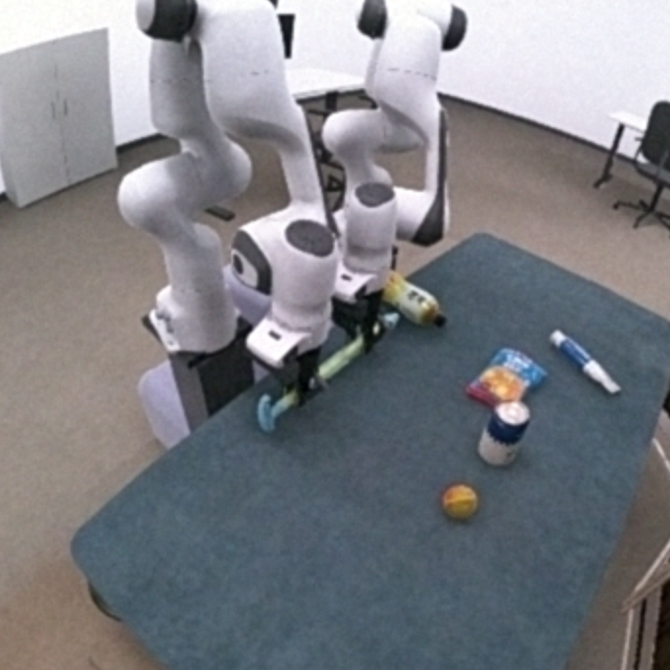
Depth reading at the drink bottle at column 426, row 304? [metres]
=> 1.06 meters
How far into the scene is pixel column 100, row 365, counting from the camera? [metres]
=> 2.00 meters
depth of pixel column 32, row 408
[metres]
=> 1.80 meters
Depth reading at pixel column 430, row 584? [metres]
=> 0.63 meters
